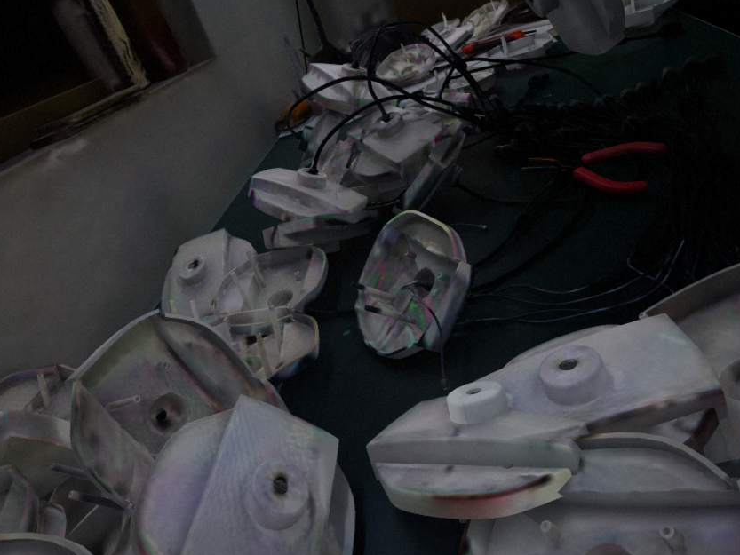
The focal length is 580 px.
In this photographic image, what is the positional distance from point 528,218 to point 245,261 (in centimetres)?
26.1

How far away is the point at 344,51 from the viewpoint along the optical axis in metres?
1.653

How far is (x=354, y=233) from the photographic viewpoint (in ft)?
1.852

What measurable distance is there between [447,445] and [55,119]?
57.1 cm

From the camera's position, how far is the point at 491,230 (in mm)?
533

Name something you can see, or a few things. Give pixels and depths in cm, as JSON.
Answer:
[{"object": "red handled pliers", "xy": [602, 186], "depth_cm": 50.2}, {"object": "white housing", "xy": [571, 0], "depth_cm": 37.5}]

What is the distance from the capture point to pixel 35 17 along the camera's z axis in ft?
2.467

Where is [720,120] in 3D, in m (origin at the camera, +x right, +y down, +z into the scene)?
(0.334, -0.150, 0.566)

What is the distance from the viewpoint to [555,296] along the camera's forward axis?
417mm

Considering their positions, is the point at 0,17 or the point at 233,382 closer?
the point at 233,382

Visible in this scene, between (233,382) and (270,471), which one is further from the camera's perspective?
(233,382)

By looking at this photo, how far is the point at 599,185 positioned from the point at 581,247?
7.7 centimetres

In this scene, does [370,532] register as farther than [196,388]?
No

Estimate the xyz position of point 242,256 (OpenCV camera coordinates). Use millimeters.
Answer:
(-125, -21, 573)

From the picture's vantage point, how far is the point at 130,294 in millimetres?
622

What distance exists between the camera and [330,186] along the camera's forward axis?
591 mm

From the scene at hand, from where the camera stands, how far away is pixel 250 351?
45.6 centimetres

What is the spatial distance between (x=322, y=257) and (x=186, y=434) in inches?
10.82
